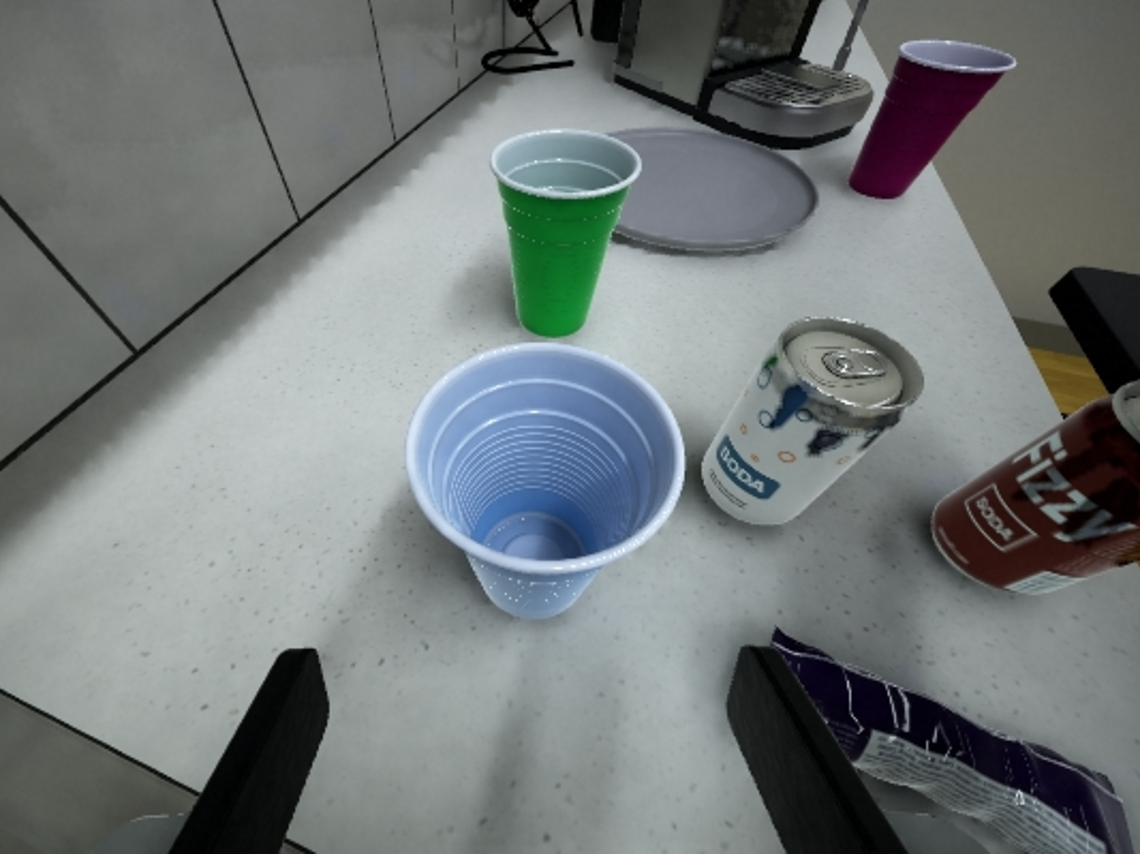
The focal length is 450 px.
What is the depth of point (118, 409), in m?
0.306
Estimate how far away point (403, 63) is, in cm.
54.4
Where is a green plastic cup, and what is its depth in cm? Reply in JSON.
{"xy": [546, 225], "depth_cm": 26.8}
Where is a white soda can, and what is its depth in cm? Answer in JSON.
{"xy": [751, 467], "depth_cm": 21.8}
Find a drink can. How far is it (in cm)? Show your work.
Position in the image: (1057, 525)
Opposite edges: (1052, 426), (1103, 573)
Size in pixels = √((1103 − 1052)² + (573 − 426)²) = 156 px
Real size ≈ 6.5 cm
Depth = focal length × real size / size in pixels = 450 × 6.5 / 156 = 18.8 cm
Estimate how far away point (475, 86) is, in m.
0.709
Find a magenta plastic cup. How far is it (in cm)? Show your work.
Position in the image: (916, 99)
Opposite edges: (887, 85), (949, 138)
Size in pixels = √((949 − 887)² + (138 − 85)²) = 82 px
Real size ≈ 7.8 cm
Depth = focal length × real size / size in pixels = 450 × 7.8 / 82 = 42.8 cm
